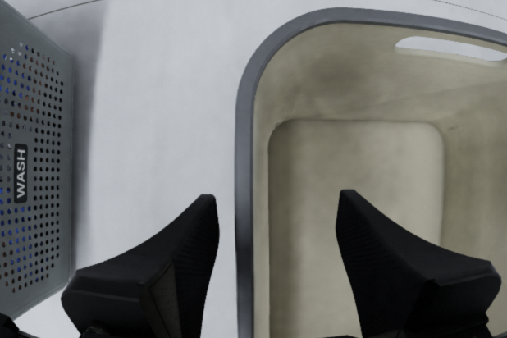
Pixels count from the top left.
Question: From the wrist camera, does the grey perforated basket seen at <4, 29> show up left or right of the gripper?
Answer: Left.

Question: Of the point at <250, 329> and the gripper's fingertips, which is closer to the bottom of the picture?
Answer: The point at <250, 329>.

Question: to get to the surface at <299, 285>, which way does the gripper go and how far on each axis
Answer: Right: 3.2 cm, down: 19.5 cm and forward: 13.0 cm.

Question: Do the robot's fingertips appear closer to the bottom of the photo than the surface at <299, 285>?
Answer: No.

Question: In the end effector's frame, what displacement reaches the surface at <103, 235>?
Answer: Left: 21.0 cm, down: 15.2 cm and forward: 15.3 cm.

